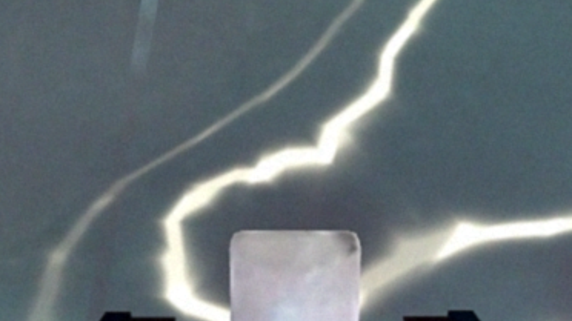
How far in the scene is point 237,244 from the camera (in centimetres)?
15.7

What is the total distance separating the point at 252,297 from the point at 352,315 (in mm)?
18

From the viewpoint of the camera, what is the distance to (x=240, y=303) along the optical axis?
0.159 meters

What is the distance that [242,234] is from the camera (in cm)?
16.0

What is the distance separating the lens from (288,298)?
0.158m

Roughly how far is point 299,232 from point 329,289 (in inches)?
0.44

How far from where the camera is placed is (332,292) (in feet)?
0.518

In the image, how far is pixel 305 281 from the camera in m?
0.157

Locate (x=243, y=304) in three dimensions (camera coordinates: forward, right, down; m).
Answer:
(0.159, -0.007, 0.025)

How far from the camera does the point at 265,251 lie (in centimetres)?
15.7

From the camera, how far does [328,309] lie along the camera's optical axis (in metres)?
0.159

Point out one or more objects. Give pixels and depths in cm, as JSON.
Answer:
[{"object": "white cover", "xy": [315, 312], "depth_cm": 15.9}]

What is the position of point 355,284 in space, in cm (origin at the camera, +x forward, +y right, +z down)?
(15.9, 1.2, 2.1)
